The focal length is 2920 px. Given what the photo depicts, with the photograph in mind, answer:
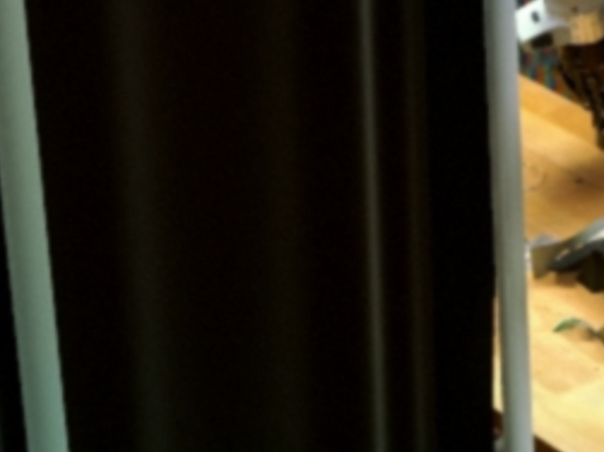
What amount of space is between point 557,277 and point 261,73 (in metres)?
1.301

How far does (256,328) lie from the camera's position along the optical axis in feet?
8.391

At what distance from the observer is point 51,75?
2.158 metres

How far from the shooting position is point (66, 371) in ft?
7.421

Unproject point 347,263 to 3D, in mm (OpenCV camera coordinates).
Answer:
(42, 34, 2701)

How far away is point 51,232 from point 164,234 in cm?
19.2

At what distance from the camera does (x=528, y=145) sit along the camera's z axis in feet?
13.241

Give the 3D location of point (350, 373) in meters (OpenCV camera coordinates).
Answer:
(0.045, 0.139, 2.754)

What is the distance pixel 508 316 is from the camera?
2739 mm

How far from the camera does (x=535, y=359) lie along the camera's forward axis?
139.25 inches

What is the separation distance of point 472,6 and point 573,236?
766mm

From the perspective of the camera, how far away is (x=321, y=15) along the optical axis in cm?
256.3

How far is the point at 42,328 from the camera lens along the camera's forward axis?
2193 mm

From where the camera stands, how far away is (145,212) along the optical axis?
2.330m

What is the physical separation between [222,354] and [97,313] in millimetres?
255

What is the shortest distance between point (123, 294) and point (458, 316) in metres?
0.817

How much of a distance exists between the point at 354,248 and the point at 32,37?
650 millimetres

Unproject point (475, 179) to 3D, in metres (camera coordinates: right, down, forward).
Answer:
(0.179, -0.049, 3.026)
